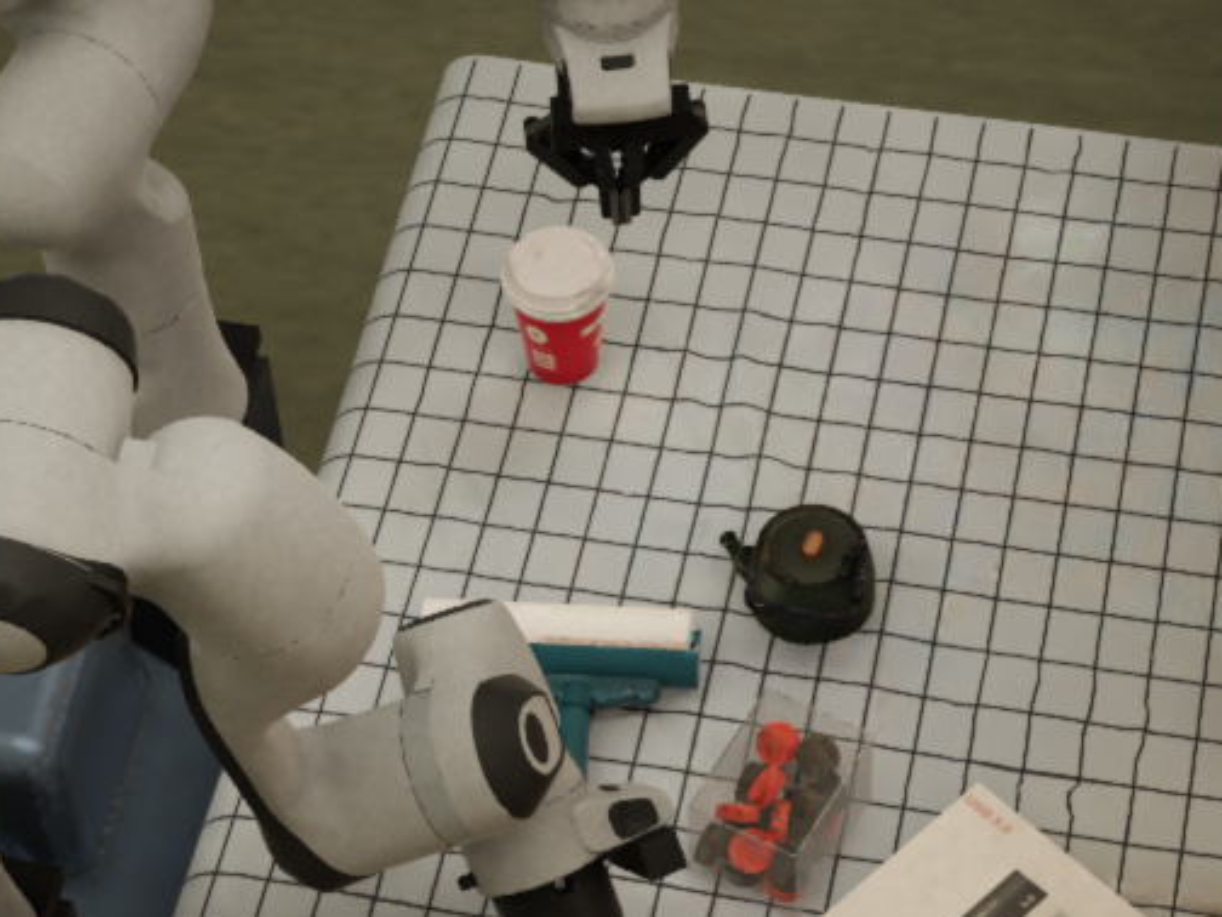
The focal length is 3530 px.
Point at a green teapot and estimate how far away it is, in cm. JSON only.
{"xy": [772, 605], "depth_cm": 244.7}
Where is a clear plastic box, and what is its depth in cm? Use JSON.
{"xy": [796, 801], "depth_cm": 234.2}
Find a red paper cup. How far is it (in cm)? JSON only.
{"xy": [566, 340], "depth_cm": 262.8}
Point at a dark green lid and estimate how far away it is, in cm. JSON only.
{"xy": [811, 554], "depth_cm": 248.8}
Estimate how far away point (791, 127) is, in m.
2.827
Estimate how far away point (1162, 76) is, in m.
3.844
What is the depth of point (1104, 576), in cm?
253.7
